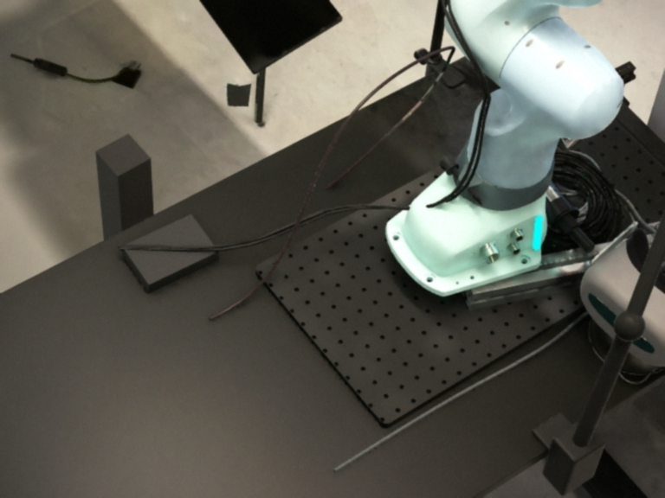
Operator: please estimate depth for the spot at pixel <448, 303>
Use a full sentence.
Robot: The picture puts the spot at pixel <448, 303> at a depth of 2.30 m.
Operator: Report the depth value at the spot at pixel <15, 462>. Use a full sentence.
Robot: The estimated depth of the spot at pixel <15, 462> from the camera is 2.14 m.
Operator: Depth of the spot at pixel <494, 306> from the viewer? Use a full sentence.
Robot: The depth of the spot at pixel <494, 306> is 2.30 m.
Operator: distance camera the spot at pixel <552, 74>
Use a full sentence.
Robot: The spot at pixel <552, 74> appears at a camera distance of 1.98 m.
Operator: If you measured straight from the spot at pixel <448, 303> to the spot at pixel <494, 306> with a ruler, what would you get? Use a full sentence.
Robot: Measured point to point, the spot at pixel <448, 303> and the spot at pixel <494, 306> are 0.06 m apart.
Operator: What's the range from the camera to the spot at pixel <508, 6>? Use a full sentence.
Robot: Looking through the camera, the spot at pixel <508, 6> is about 1.99 m away.
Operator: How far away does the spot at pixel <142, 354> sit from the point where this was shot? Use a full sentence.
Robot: The scene depth at the spot at pixel <142, 354> is 2.24 m.
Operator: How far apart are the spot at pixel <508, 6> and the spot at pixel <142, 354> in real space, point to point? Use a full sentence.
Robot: The straight-line distance between the spot at pixel <508, 6> and the spot at pixel <142, 354> is 0.67 m.
